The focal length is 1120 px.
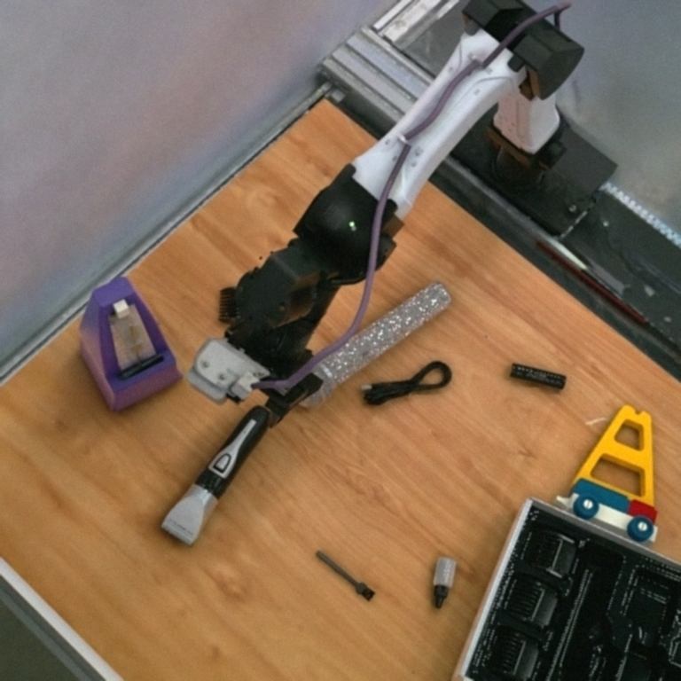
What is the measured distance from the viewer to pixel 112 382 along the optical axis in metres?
1.26

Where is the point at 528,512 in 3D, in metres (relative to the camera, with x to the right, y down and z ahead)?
(0.208, 0.190, 1.244)

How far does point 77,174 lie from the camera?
4.029 ft

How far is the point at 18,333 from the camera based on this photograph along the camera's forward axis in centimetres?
137.6

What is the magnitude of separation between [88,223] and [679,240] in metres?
0.75

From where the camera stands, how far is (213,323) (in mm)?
1371

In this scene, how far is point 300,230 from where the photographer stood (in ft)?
3.52

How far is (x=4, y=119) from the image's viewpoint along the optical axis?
41.54 inches

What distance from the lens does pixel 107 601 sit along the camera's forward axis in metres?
1.23

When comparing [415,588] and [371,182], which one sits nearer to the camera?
[371,182]

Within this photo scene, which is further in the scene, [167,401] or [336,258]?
[167,401]

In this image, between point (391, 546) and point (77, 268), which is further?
point (77, 268)

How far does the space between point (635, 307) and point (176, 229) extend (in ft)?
1.94

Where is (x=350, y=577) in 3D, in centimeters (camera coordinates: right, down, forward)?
(1.1, 26.6, 125.8)

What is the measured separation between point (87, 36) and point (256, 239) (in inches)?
16.11

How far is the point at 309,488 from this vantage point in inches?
51.16

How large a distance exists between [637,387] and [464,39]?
0.55m
